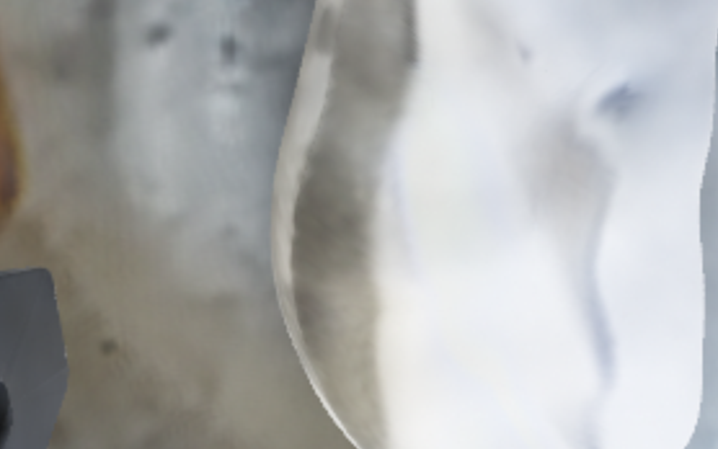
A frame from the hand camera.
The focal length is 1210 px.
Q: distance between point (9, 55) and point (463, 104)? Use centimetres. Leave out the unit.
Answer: 7.2
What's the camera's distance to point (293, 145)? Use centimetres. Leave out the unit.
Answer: 16.5
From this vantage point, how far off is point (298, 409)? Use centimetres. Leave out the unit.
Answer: 19.7
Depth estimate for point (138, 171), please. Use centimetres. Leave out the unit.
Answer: 18.2
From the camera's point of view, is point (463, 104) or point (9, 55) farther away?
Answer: point (9, 55)
